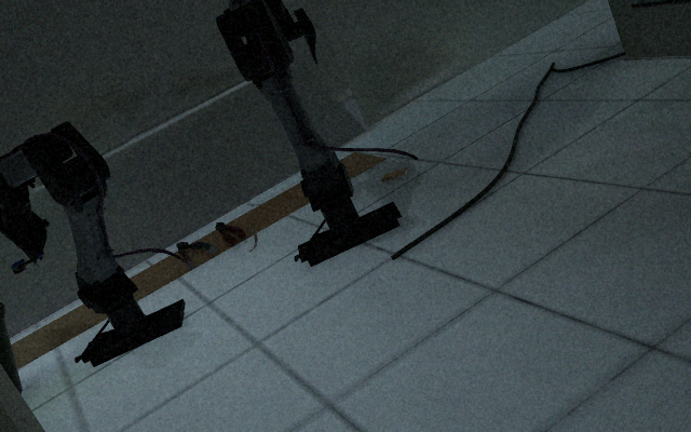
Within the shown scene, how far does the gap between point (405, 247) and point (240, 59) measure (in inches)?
17.28

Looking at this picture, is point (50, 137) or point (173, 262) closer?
point (50, 137)

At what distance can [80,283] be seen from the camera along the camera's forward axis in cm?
155.8

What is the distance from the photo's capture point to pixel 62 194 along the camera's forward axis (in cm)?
137.1

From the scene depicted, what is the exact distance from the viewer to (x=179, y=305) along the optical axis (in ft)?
5.255

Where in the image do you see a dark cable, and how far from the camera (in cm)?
(517, 132), 173.2 cm

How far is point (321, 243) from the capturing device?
1574mm

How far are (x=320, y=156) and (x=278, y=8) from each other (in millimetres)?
352

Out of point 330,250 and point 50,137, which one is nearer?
point 50,137

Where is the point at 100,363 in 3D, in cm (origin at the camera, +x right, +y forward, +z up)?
(-46.9, 157.3, -28.3)

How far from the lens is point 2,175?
1529mm

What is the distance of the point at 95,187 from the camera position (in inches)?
55.99

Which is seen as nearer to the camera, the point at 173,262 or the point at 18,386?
the point at 18,386

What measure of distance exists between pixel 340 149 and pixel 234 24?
0.965 feet

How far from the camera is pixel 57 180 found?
1353mm

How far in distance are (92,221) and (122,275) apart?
0.164m

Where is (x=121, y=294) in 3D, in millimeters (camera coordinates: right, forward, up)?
(-431, 1576, -150)

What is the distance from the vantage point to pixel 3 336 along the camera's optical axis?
155.7 centimetres
